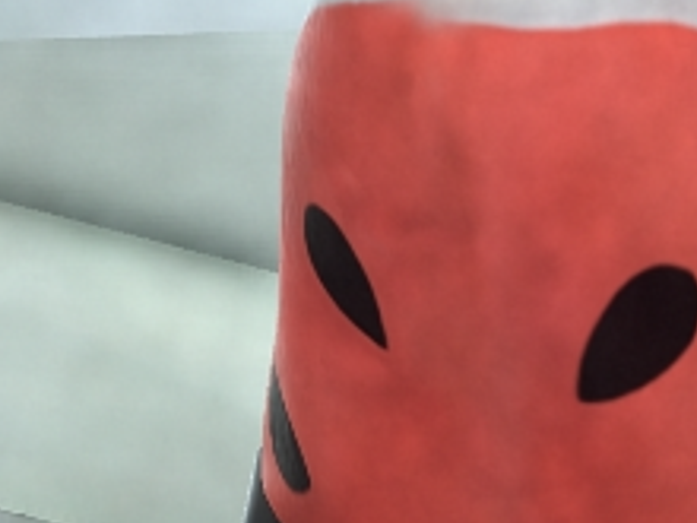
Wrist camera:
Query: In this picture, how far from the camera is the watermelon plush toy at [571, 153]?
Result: 150 mm
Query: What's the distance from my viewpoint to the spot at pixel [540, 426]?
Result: 160 mm
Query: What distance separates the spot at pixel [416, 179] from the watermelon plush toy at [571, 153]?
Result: 11 mm
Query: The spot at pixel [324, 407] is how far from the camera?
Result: 171 mm
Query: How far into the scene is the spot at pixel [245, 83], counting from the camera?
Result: 354 mm
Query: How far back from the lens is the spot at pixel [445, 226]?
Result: 155 mm
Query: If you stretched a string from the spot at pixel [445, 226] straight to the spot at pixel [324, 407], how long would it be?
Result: 23 mm
